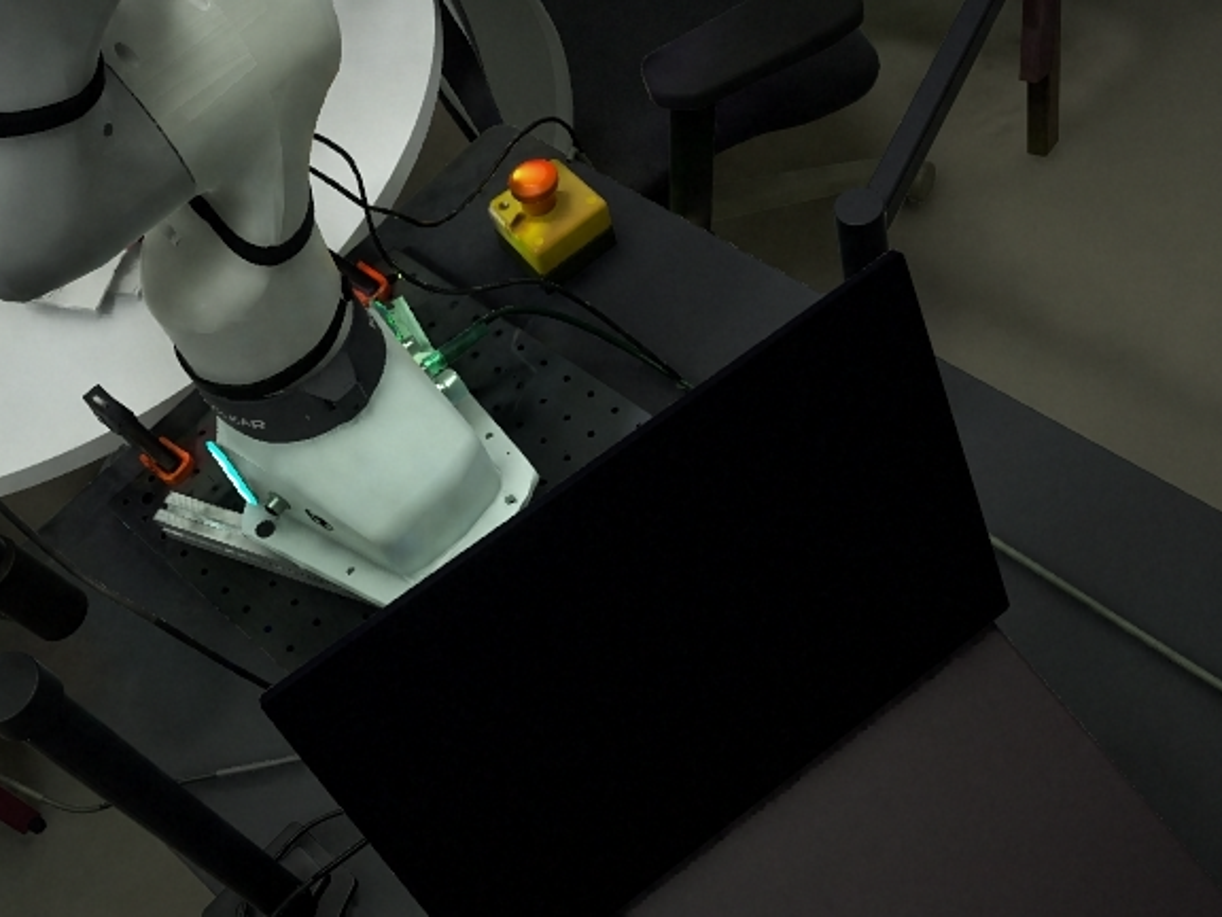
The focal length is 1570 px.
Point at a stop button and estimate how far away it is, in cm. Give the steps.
Location: (548, 223)
Edge pixels: (513, 258), (587, 185)
Size in the image = sqrt((587 - 513)^2 + (258 - 185)^2) = 104 px
Actual size: about 8.4 cm
Distance from the camera = focal length * actual size / size in the image = 1570 * 8.4 / 104 = 126.8 cm
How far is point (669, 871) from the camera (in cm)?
84.2
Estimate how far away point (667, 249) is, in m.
1.238
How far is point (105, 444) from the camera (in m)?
1.334
